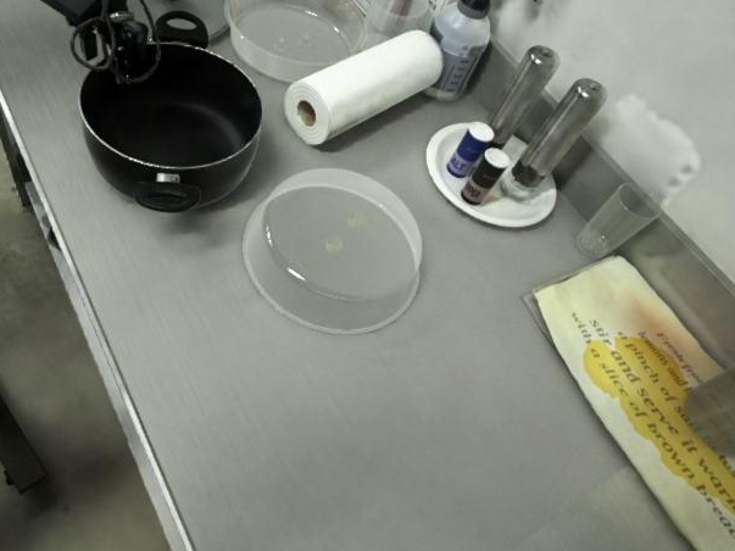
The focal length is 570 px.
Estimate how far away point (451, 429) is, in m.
0.710
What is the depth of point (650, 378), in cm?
79.7
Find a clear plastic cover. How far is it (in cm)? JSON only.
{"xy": [295, 237], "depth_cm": 74.4}
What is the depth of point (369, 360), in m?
0.739
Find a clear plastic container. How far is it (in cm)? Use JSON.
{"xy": [319, 27], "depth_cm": 110.1}
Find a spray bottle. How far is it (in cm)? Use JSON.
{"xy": [458, 23], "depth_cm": 95.0}
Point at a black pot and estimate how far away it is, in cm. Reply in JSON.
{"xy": [205, 151], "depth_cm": 87.2}
